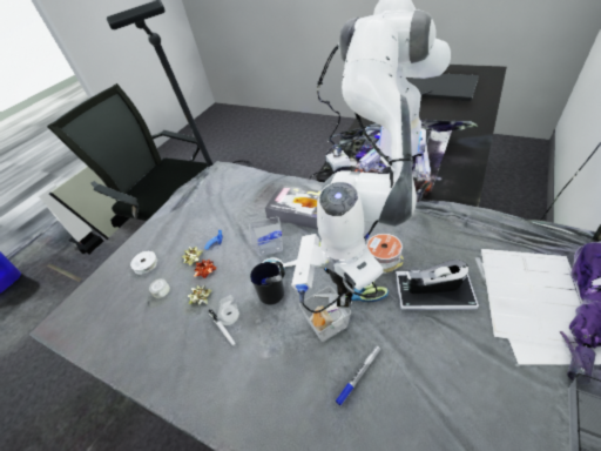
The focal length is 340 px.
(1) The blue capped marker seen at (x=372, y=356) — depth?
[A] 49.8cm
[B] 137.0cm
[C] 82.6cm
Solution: C
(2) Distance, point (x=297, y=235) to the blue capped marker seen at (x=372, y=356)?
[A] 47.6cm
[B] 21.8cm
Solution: A
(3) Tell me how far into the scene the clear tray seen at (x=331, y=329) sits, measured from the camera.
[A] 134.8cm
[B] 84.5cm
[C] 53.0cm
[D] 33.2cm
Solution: B
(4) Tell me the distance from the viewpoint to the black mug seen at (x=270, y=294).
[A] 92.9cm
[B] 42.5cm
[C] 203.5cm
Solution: A
